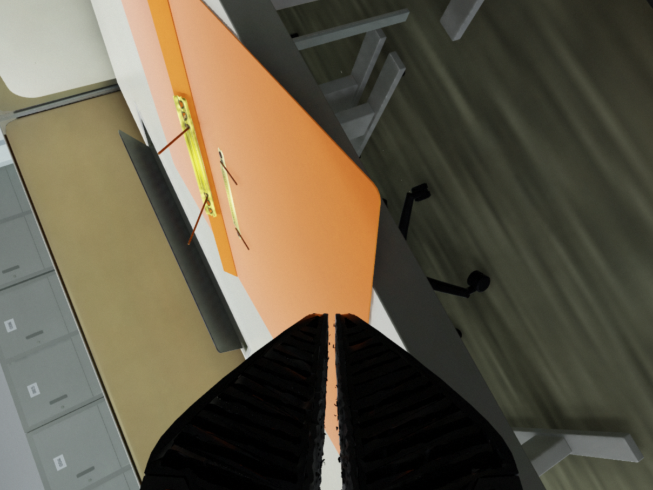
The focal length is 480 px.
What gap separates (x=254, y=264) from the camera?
0.438 metres

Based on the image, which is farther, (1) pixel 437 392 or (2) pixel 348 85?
(2) pixel 348 85

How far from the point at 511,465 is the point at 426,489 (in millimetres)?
14

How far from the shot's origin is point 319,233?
23.8 centimetres

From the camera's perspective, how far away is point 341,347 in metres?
0.102

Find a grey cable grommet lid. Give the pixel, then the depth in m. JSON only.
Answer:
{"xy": [217, 286], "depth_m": 0.931}

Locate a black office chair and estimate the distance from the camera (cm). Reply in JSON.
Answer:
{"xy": [477, 283], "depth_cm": 152.6}

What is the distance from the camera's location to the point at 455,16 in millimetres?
1192

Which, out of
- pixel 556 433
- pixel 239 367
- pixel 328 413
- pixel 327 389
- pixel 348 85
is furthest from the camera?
pixel 348 85

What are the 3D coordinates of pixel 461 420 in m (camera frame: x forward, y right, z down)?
(0.084, 0.024, 0.031)

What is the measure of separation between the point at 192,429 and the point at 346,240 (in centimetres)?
13.5

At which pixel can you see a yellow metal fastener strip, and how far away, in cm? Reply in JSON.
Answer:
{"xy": [197, 170], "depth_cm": 44.8}

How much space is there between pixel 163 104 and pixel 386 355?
531 mm

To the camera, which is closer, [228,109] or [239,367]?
[239,367]

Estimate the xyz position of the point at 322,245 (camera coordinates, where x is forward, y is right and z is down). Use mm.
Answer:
(241, -2, 0)

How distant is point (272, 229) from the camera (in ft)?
1.058

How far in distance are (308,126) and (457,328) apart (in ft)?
5.825

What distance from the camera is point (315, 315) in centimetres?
11.6

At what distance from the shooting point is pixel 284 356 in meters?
0.102

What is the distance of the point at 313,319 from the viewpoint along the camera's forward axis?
0.373 feet
